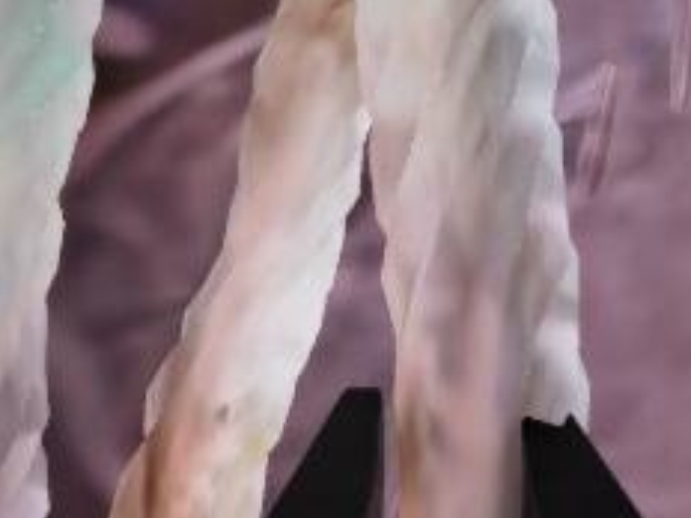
Taking depth into account, what's the distance between the spot at pixel (284,81) and the spot at pixel (424,19)? Report lengths in centimetres. Digits only. 4
What's the as-the-crow-flies distance from the spot at pixel (242,323) to the spot at pixel (501,183)? Report lengths in centimetres. Digits only. 5
which is deeper the spot at pixel (254,510) or the spot at pixel (424,19) spot at pixel (254,510)
In this image, which is closer: the spot at pixel (284,81) or the spot at pixel (501,183)? spot at pixel (501,183)
Let me know the depth of the spot at pixel (424,138). Report lengths in centimetres. Digits only. 9
Checking: how far is the spot at pixel (242,323) from my camera right now? Report lengths in centimetres. Digits only. 13
The spot at pixel (320,299) is less than 6 centimeters from camera, true? Yes or no? No
